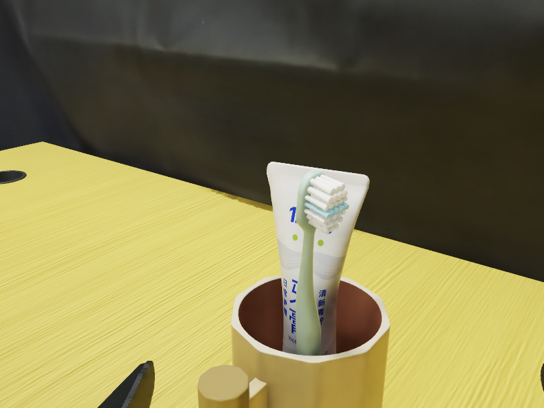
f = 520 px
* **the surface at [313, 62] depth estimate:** 54.7 cm.
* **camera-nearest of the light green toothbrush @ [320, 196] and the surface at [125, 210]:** The light green toothbrush @ [320, 196].
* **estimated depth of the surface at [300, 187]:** 19.6 cm.
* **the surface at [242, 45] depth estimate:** 61.5 cm.
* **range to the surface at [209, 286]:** 50.0 cm.
